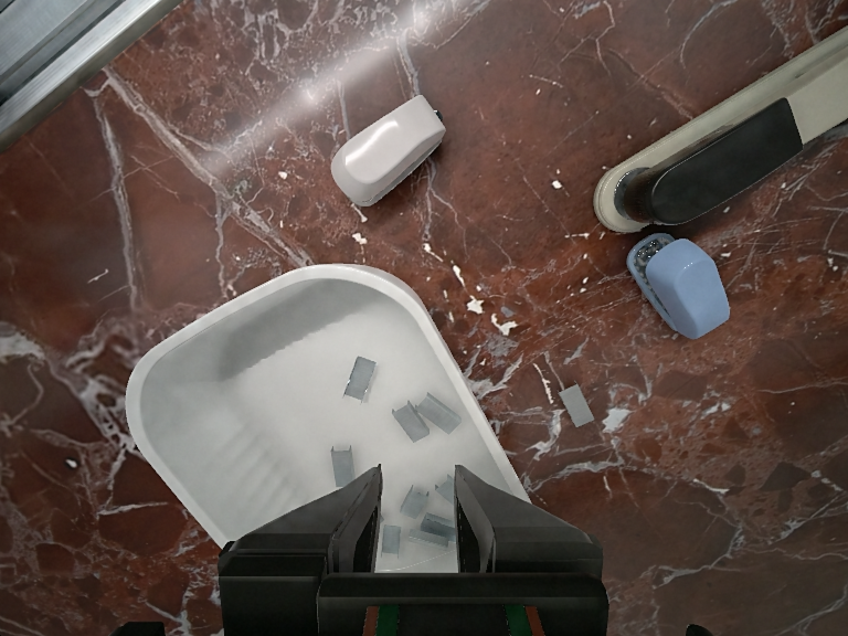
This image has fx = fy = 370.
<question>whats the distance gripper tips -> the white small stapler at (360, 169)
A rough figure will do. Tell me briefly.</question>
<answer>The gap is 0.14 meters.</answer>
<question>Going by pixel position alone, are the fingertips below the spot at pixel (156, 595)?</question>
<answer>No.</answer>
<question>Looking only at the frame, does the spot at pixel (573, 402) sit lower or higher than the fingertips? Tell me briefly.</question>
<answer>In the frame, the spot at pixel (573, 402) appears higher than the fingertips.</answer>
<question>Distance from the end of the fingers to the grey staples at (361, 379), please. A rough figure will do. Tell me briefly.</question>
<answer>0.10 meters from the fingertips.</answer>
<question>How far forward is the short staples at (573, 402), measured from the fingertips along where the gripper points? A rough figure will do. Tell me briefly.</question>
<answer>The short staples at (573, 402) is 0.09 meters ahead.</answer>
